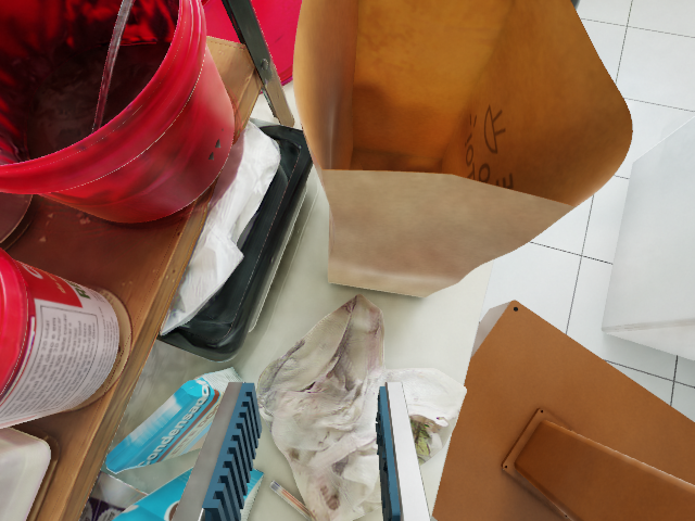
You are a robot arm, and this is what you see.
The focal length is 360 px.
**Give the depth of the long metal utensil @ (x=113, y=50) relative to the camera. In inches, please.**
Close to 10.3 in.

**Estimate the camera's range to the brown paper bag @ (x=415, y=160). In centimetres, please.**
The brown paper bag @ (x=415, y=160) sits about 46.6 cm away.

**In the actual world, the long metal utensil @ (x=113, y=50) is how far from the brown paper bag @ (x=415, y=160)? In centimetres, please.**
Close to 32.8 cm.

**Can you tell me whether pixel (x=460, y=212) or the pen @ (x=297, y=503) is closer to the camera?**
Pretty sure it's pixel (x=460, y=212).

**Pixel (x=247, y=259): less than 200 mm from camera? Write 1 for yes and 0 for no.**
0

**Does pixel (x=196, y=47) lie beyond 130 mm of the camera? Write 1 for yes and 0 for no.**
1

